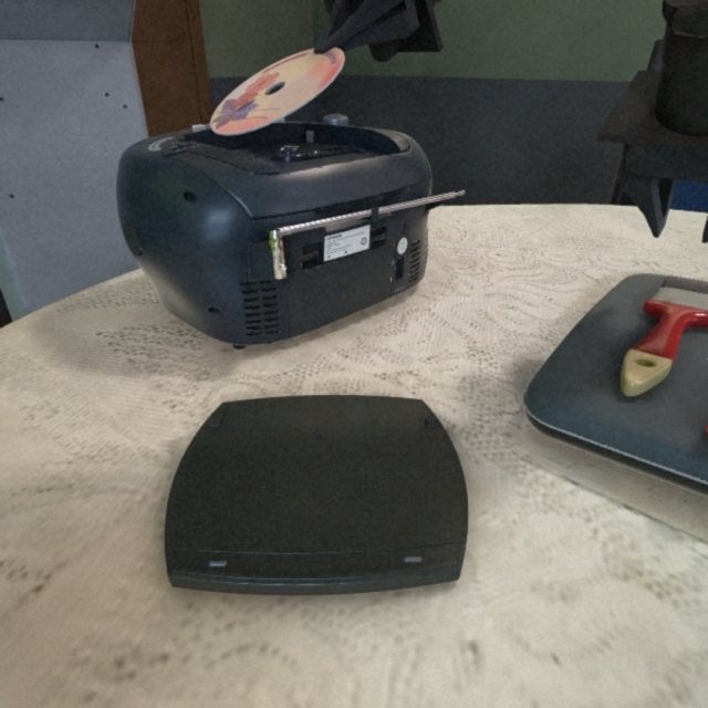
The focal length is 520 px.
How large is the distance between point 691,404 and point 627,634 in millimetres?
137

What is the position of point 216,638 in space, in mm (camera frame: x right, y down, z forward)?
(-55, 113, 207)

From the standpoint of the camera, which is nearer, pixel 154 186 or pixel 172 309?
pixel 154 186

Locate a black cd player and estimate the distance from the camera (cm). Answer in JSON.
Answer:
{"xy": [363, 183], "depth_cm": 39.9}

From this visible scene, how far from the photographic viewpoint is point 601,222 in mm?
715

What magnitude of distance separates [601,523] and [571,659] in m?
0.08

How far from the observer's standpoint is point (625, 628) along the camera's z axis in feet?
0.69

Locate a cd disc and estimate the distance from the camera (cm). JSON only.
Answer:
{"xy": [303, 86], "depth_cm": 39.4}

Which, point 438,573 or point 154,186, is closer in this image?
point 438,573

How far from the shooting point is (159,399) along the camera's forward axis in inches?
13.64

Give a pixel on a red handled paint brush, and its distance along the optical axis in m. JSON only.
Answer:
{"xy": [643, 374], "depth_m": 0.293}

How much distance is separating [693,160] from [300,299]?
0.26m

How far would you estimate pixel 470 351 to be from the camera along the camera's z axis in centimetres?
41.1

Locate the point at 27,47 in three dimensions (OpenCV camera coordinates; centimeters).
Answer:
(-31.5, -29.6, 50.3)

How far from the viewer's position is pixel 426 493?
0.26m

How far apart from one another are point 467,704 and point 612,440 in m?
0.15

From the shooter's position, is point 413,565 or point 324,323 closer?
point 413,565

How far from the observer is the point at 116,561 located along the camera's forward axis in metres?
0.24

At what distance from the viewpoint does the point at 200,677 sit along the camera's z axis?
0.636ft

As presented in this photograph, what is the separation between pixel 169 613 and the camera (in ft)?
0.71

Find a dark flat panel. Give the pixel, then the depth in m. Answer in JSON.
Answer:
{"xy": [373, 530], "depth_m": 0.240}
